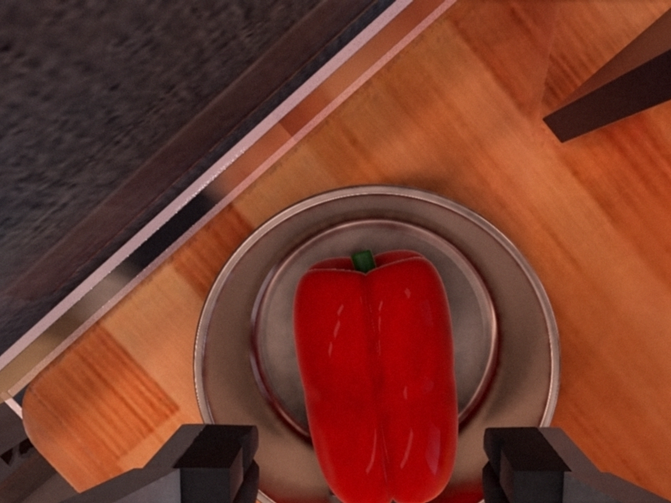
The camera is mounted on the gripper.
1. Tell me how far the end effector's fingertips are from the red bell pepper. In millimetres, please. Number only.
18
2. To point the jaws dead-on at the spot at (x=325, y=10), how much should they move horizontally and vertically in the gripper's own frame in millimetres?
left 15 / up 118
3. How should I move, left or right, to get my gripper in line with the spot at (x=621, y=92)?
right
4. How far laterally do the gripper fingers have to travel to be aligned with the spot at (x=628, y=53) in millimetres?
right 75
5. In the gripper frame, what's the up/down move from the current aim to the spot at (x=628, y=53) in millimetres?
up 98
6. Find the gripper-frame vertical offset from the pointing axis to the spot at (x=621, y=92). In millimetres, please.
up 81
